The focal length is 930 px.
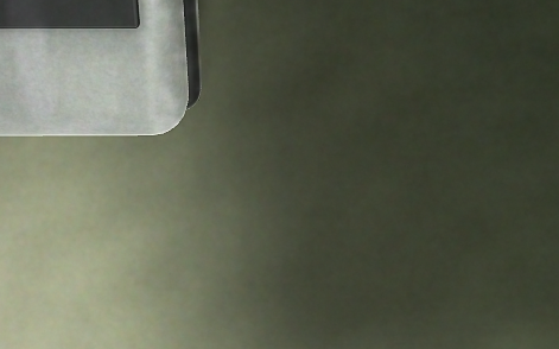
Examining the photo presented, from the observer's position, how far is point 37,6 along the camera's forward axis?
0.906 meters

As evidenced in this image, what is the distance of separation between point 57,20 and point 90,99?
9.2 cm

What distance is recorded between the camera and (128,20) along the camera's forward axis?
91.3 centimetres

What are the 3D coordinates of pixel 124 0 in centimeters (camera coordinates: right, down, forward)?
(-15.2, -17.0, 90.2)

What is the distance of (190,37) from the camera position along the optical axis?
3.374 ft

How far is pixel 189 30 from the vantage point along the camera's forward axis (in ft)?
3.357

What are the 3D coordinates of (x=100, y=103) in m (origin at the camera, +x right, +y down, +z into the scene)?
(-0.187, -0.074, 0.967)

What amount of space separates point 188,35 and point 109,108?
5.00 inches

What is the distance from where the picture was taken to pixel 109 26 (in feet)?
3.006

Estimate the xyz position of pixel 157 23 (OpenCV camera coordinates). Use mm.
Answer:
(-122, -152, 926)

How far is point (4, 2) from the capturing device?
904 mm

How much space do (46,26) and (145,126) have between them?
146mm

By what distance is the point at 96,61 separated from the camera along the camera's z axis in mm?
942

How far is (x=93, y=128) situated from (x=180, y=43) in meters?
0.132

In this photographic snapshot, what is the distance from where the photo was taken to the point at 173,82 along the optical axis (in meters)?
0.969

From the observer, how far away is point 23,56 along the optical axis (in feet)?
3.086
